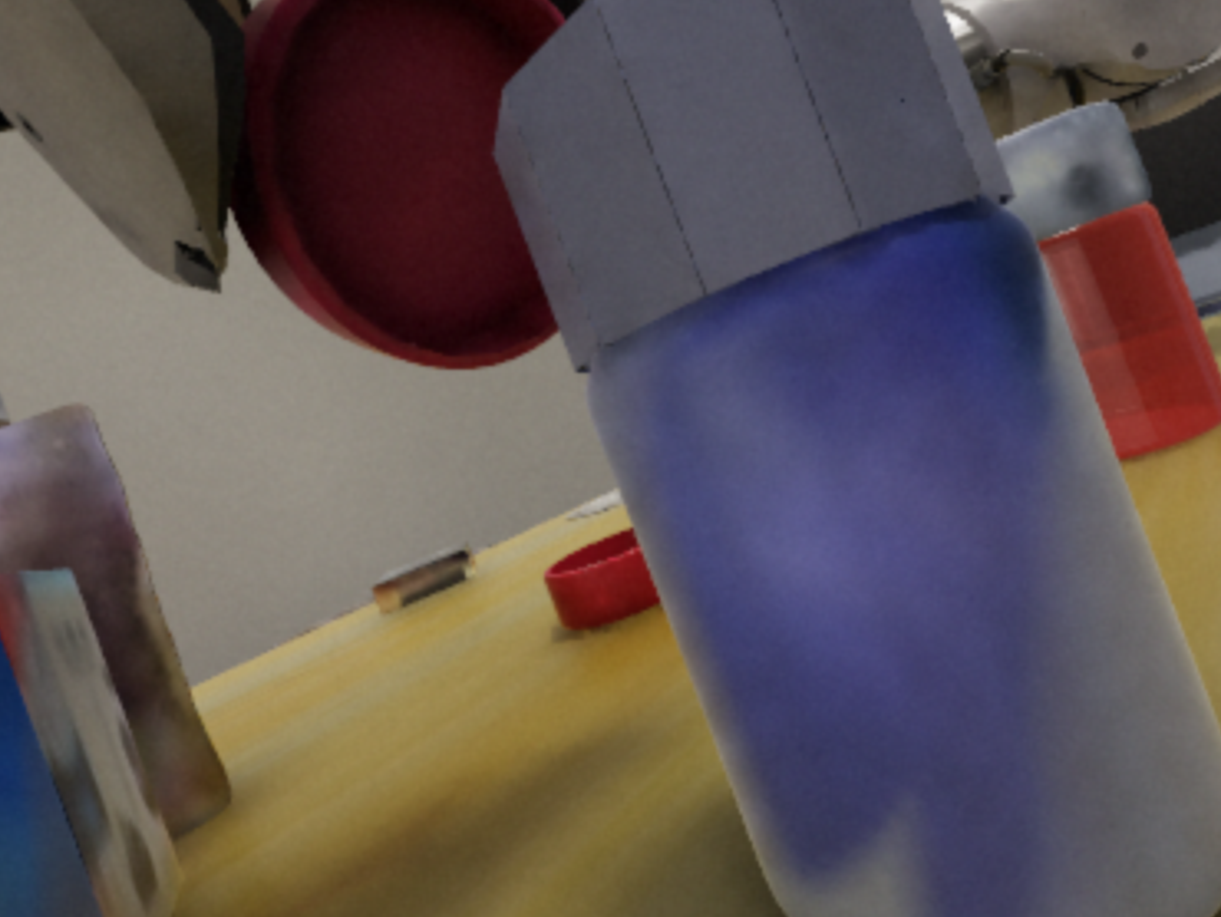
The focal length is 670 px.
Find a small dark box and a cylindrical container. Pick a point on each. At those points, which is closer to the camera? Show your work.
Small dark box: pixel (394, 582), depth ≈ 42.6 cm
Cylindrical container: pixel (985, 664), depth ≈ 5.4 cm
Compare the depths: 5.4 < 42.6
Closer to the camera: cylindrical container
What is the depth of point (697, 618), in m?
0.07
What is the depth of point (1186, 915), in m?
0.06
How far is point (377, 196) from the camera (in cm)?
11.0
